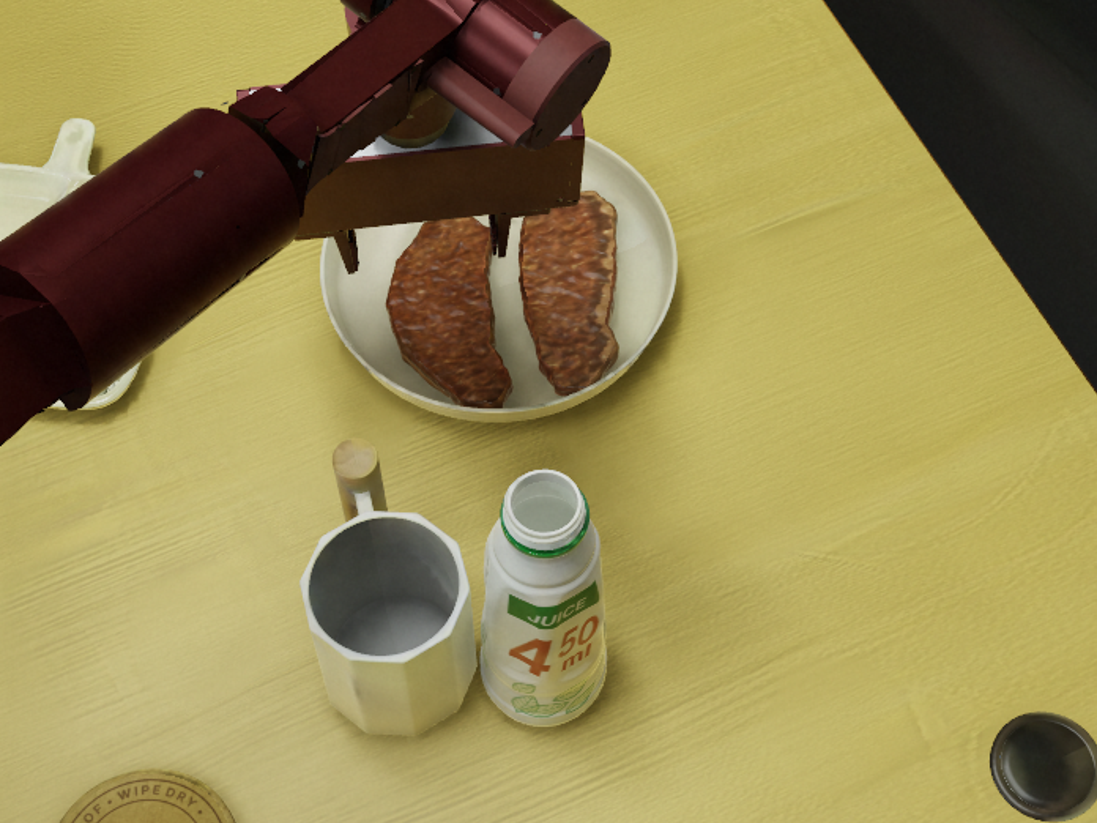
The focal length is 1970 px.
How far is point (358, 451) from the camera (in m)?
1.004
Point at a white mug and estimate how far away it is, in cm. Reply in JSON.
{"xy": [379, 651], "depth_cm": 105.2}
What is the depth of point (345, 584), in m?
1.027
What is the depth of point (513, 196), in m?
0.983
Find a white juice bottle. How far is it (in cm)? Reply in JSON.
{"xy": [558, 536], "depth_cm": 88.2}
